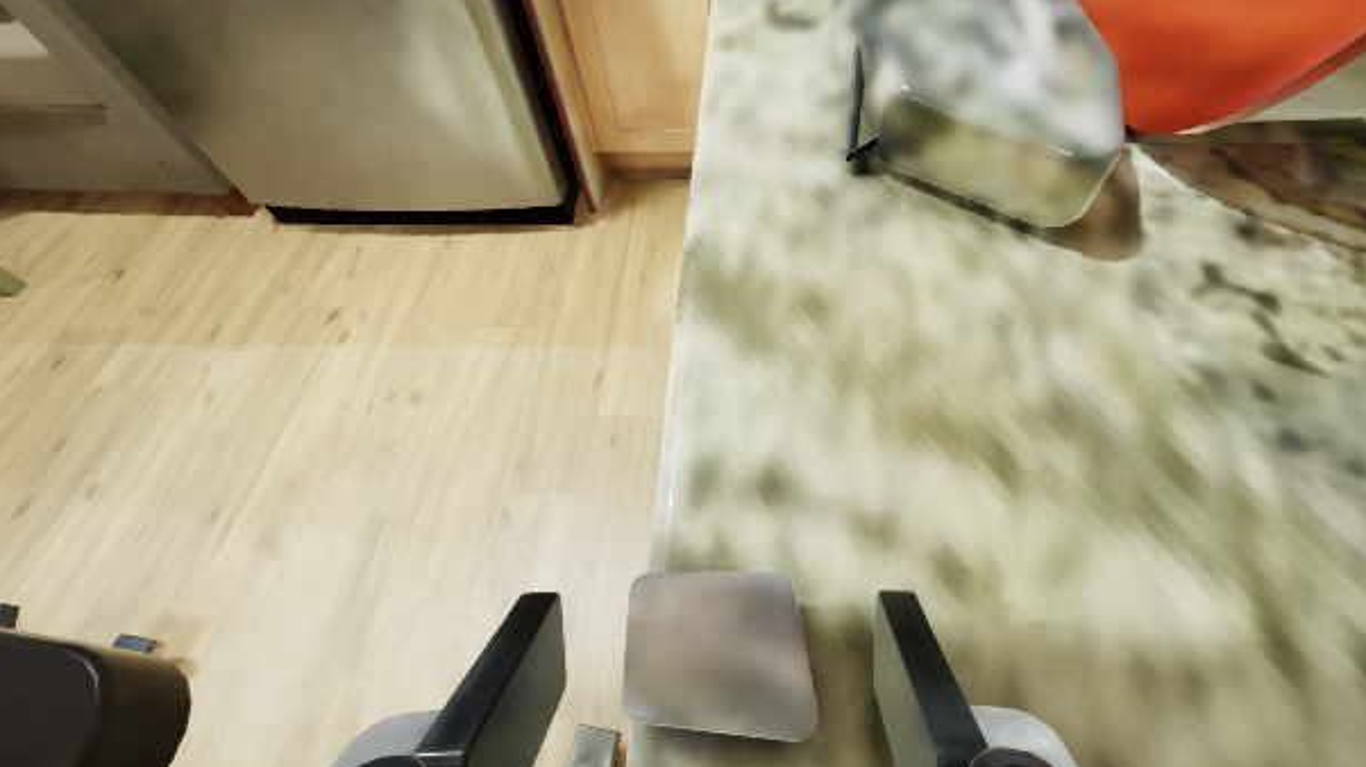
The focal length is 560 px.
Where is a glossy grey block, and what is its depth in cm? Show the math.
Position in the image: (958, 39)
Edges: (835, 48), (1109, 48)
Size in pixels = 1109 - 835 = 274 px
Actual size ~ 10.3 cm
Distance = focal length * actual size / size in pixels = 560 * 10.3 / 274 = 21.1 cm
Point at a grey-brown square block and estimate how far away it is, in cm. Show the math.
Position in the image: (702, 625)
Edges: (624, 656), (807, 656)
Size in pixels = 807 - 624 = 183 px
Actual size ~ 3.6 cm
Distance = focal length * actual size / size in pixels = 560 * 3.6 / 183 = 11.0 cm
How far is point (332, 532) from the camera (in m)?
0.99
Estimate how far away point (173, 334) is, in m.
1.24
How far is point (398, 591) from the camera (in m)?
0.93
